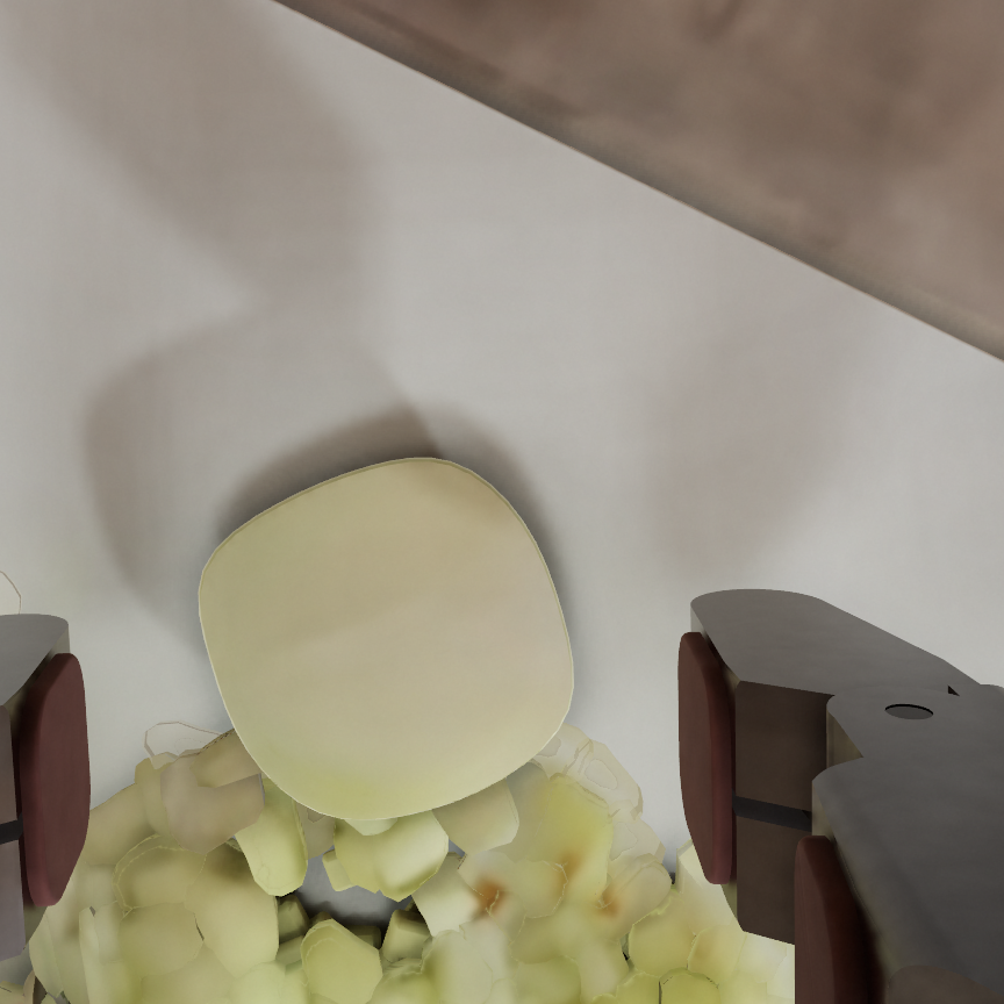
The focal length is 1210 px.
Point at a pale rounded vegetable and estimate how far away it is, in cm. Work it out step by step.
Position in the image: (361, 697)
Edges: (222, 696), (554, 586)
Apparent span = √((554 − 222)² + (696 − 586)²) = 350 px
Real span ≈ 6.5 cm
Depth = focal length × real span / apparent span = 1210 × 6.5 / 350 = 22.5 cm
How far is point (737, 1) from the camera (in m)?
0.24
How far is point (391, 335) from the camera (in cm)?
24.1
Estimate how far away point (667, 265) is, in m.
0.24
